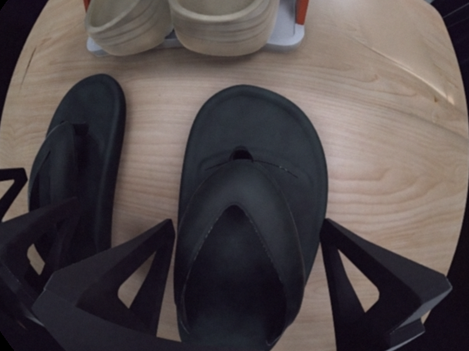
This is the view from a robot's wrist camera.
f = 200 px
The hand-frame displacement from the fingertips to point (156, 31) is 0.078 m left, 0.128 m up and 0.085 m forward.
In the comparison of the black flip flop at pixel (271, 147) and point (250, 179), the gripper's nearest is point (250, 179).
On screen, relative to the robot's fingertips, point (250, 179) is higher.
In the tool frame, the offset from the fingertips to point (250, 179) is 0.001 m right, 0.028 m up and 0.010 m forward.
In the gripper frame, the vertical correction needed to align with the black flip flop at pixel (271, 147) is 0.030 m up.
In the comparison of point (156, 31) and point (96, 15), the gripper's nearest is point (156, 31).
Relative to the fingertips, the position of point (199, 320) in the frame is lower.
